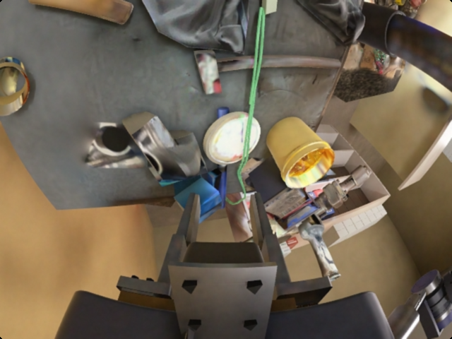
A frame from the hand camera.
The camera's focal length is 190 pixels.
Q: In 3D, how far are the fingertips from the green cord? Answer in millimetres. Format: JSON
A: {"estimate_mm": 248}
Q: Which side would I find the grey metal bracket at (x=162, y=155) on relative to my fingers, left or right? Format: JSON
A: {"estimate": "left"}
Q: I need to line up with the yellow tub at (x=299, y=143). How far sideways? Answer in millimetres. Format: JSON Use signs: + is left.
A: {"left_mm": -123}
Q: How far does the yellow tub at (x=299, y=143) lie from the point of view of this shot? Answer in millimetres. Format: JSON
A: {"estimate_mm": 307}
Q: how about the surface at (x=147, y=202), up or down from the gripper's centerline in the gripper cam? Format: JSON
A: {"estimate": "down"}
